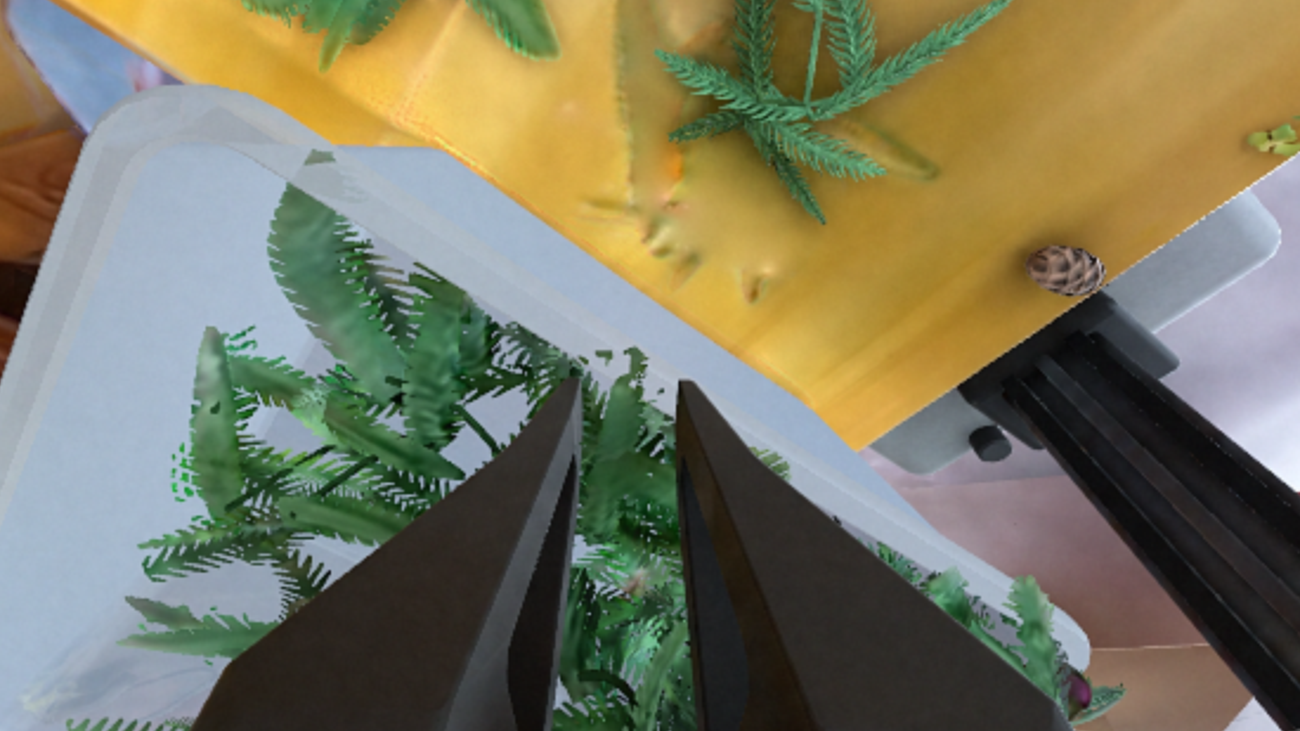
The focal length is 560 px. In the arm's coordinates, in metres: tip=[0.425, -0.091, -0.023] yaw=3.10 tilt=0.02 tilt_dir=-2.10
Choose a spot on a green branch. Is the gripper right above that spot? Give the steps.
Green branch: at (762, 102)
Spot straight below the gripper: (629, 372)
Gap right in the image ≈ 0.049 m
Gap up in the image ≈ 0.031 m
Image right, in the arm's axes = (cos(yaw), sin(yaw)) = (cos(3.10), sin(3.10)) = (-0.999, 0.042)
Image up, in the arm's axes = (-sin(yaw), cos(yaw)) = (-0.042, -0.999)
Move = gap right × image right + gap up × image up = 0.049 × (-0.999, 0.042) + 0.031 × (-0.042, -0.999) = (-0.050, -0.029) m
Goal = tip + move = (0.425, -0.091) + (-0.050, -0.029) = (0.375, -0.120) m
Distance to move = √((-0.050)² + (-0.029)²) = 0.058 m
Lined up (within 0.02 m)? 0.058 ≥ 0.02, so no
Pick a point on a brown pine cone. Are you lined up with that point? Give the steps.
Brown pine cone: at (1081, 273)
Spot straight below the gripper: (629, 372)
Gap right in the image ≈ 0.192 m
Gap up in the image ≈ -0.038 m (as if seen from straight overhead; perspective puts the point's pixel above the landing spot)
Image right, in the arm's axes = (cos(yaw), sin(yaw)) = (cos(3.10), sin(3.10)) = (-0.999, 0.042)
Image up, in the arm's axes = (-sin(yaw), cos(yaw)) = (-0.042, -0.999)
Move = gap right × image right + gap up × image up = 0.192 × (-0.999, 0.042) + (-0.038) × (-0.042, -0.999) = (-0.190, 0.046) m
Goal = tip + move = (0.425, -0.091) + (-0.190, 0.046) = (0.235, -0.045) m
Distance to move = √((-0.190)² + 0.046²) = 0.195 m
Lined up (within 0.02 m)? 0.195 ≥ 0.02, so no
